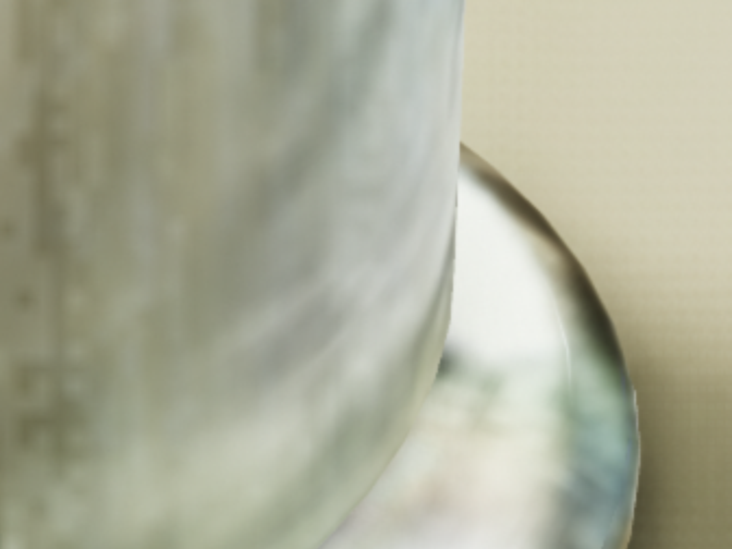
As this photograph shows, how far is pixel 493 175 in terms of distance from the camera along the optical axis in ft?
1.046

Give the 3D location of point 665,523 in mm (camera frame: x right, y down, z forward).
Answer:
(33, 27, 294)

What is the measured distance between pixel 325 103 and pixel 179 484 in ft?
0.129

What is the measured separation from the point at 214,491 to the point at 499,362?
0.175ft

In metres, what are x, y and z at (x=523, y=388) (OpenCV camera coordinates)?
(0.017, 0.012, 0.289)

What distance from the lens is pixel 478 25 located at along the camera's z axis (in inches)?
14.04

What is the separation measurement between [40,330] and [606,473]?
0.276 ft

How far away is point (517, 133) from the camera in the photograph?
0.341m

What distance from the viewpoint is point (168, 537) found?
0.812 ft

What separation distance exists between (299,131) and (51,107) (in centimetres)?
2.9

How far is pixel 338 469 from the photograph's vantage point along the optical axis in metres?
0.264

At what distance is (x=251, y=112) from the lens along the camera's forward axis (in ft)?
0.727

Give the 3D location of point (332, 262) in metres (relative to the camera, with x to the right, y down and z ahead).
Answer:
(-0.003, -0.001, 0.244)

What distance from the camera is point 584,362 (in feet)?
0.964

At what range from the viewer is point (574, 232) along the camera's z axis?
1.074 feet

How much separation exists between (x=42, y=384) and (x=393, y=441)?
58 mm

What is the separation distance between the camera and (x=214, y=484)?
0.248 meters
